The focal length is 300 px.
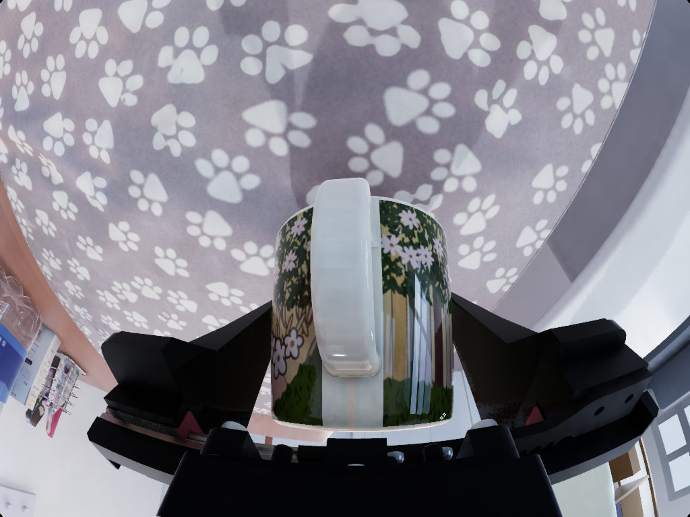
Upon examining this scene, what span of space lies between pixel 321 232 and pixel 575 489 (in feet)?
0.967

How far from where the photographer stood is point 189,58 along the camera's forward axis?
10.7 centimetres

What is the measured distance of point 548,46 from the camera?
3.78 inches

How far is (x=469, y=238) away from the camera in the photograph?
0.591 ft

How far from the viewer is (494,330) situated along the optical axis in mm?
88

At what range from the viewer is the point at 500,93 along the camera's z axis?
0.117 metres

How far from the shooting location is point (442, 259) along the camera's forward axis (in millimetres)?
111

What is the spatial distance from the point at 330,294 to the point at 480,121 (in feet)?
0.401

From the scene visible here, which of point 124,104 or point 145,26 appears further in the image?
point 124,104

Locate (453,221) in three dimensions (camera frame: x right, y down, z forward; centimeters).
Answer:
(6.6, -2.2, 17.0)

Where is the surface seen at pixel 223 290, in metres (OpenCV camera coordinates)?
(-0.092, 0.024, 0.211)

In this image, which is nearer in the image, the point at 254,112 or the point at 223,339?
the point at 223,339

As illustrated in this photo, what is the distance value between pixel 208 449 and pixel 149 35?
16.9 cm

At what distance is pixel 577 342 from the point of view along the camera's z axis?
0.174ft

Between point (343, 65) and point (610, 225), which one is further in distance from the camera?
point (610, 225)

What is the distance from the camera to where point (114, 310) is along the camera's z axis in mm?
251

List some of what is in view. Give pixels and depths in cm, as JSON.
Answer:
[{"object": "coffee cup", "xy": [336, 321], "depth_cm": 6.2}, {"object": "wire desk organizer", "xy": [81, 371], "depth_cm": 42.6}]

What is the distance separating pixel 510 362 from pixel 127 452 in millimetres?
115
